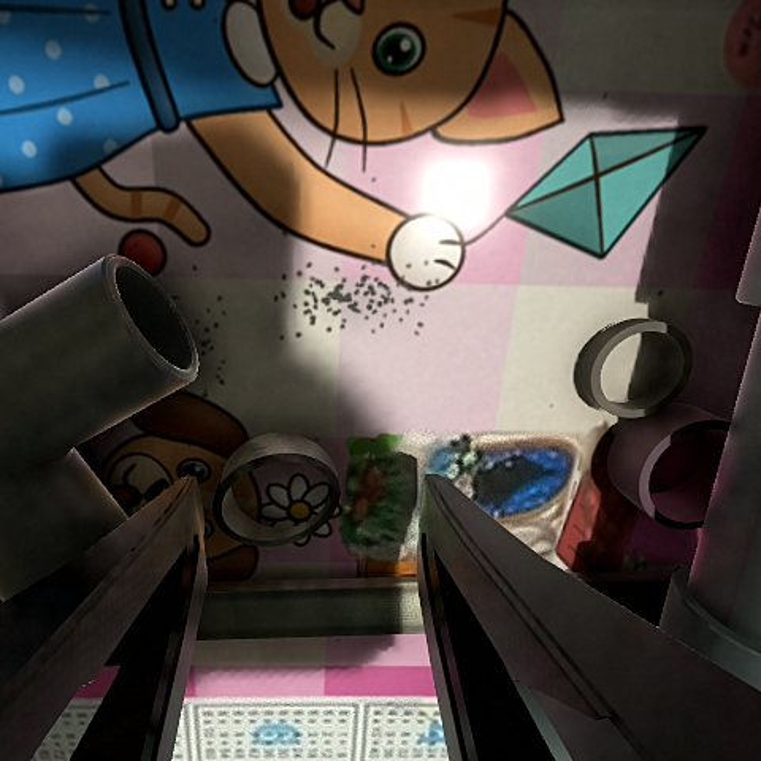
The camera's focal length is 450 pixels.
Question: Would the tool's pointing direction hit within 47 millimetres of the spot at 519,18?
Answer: No

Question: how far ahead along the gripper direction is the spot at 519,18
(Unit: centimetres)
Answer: About 2.8 centimetres, forward only.

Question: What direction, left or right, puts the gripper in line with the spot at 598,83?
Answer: Right, judging by the image.

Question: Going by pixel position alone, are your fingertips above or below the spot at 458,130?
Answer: The fingertips appear below the spot at 458,130 in the picture.

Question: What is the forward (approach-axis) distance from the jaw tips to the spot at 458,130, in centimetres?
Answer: It's 2.4 centimetres.

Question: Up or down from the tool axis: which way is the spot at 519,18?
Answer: It's up in the gripper's frame.

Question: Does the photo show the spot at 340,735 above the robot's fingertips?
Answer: No.

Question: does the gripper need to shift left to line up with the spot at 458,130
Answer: No

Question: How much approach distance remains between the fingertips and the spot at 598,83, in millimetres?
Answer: Looks like 26 millimetres.

